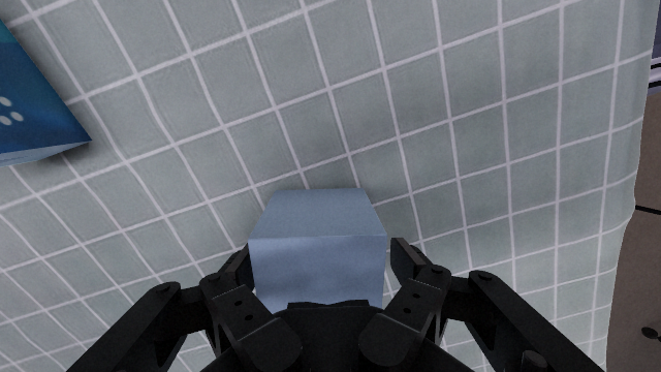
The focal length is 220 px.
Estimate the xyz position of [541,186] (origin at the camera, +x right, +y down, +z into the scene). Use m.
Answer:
(0.175, 0.000, 0.183)

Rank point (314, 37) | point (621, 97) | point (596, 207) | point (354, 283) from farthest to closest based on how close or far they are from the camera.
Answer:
point (596, 207) → point (621, 97) → point (314, 37) → point (354, 283)

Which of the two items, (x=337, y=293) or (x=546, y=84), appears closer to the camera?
(x=337, y=293)

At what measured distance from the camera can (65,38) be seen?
0.454 feet

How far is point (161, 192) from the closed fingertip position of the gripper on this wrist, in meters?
0.14

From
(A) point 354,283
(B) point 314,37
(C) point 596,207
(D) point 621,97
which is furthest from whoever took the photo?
(C) point 596,207

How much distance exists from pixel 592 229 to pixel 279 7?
1.024 ft

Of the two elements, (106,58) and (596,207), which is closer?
(106,58)

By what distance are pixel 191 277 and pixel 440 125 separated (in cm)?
24.5

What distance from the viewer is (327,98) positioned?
154mm

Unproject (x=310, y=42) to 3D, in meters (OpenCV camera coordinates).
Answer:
(-0.013, -0.092, 0.143)

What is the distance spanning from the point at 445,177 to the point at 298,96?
5.09 inches

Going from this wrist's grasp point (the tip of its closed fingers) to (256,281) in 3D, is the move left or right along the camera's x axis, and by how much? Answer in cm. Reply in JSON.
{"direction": "left", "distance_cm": 3.6}

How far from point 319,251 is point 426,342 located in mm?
59

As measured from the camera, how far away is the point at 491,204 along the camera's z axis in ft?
0.61

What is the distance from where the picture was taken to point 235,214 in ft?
0.59

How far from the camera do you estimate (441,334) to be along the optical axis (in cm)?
9.1

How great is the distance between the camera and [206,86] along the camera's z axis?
0.15 meters

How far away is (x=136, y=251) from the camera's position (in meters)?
0.19

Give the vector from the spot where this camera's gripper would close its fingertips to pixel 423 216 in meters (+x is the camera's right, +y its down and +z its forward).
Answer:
(0.083, -0.017, 0.038)

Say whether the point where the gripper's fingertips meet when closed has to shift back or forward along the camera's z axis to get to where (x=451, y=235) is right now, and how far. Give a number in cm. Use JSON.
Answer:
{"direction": "forward", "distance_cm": 4.5}

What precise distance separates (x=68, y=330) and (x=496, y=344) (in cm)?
35.3

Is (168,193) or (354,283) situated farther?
(168,193)

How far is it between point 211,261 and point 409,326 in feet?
0.61

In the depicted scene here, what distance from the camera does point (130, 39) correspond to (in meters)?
0.14

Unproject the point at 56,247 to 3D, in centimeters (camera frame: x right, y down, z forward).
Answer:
(-23.0, 5.1, 18.6)

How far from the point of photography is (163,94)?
0.488 feet
